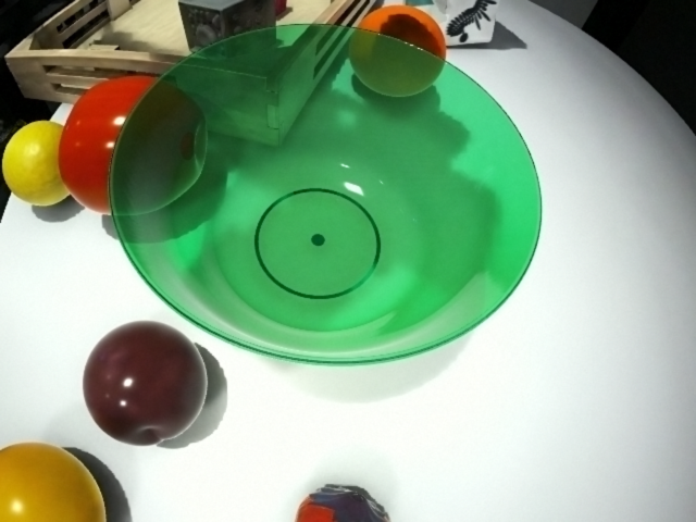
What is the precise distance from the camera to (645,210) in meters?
0.254

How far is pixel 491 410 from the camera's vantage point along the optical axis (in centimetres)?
15.8

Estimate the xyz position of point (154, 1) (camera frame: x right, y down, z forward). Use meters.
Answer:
(-0.227, -0.305, 0.286)

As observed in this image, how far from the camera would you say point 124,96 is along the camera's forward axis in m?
0.121

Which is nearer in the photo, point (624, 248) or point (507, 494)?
point (507, 494)

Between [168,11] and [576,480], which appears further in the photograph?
[168,11]

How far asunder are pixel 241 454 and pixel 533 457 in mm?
148

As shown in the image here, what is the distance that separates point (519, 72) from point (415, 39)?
0.200 m

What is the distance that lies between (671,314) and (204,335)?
0.349 meters

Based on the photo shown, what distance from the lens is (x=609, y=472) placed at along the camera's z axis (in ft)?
0.479

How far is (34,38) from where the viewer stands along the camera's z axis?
176 mm

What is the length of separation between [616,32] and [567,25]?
30.70 inches

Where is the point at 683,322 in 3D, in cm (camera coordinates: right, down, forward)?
(29.8, 5.5, 20.5)

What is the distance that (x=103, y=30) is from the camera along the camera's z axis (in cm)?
25.3

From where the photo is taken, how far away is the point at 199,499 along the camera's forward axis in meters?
0.121

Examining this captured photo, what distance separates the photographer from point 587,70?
374 mm

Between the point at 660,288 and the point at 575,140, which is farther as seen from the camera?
the point at 575,140
